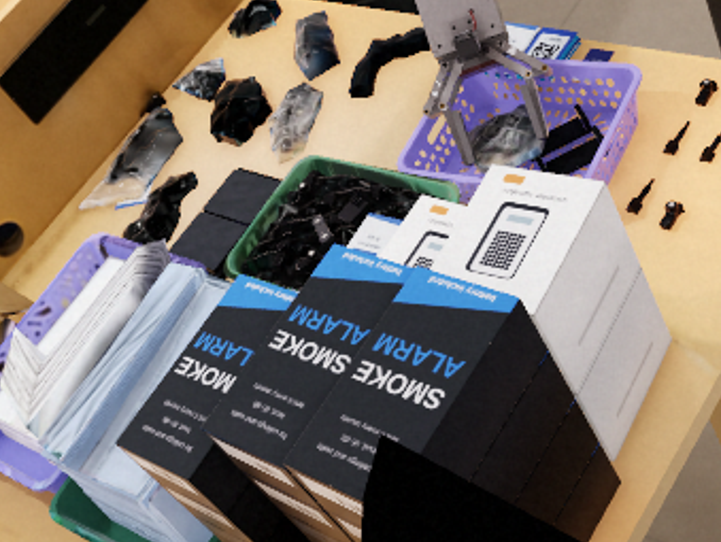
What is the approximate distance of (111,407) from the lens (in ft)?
4.029

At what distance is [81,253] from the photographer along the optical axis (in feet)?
4.833

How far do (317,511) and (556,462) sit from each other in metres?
0.192

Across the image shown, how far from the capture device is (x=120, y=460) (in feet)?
3.841

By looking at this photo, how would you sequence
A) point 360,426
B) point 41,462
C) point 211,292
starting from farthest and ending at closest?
point 41,462 > point 211,292 > point 360,426

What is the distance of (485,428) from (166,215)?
77.1cm

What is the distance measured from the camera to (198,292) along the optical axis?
4.169 ft

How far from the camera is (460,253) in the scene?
0.989m

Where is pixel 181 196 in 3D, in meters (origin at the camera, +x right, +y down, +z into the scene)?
(-0.230, -0.096, 1.572)

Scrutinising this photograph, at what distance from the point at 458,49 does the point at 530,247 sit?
1.243 feet

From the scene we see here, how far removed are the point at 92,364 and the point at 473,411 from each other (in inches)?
21.14

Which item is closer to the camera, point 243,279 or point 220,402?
point 220,402

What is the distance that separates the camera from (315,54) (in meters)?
1.606

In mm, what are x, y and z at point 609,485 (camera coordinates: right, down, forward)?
(212, 183, 1045)

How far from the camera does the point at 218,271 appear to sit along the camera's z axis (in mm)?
1433

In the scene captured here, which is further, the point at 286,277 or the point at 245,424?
the point at 286,277

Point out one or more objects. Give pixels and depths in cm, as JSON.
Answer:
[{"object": "black rectangular panel", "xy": [35, 64], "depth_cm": 158.4}, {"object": "purple plastic basket", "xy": [622, 75], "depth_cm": 129.2}, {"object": "black box", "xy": [466, 368], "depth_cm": 85.2}]

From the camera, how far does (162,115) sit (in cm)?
168.5
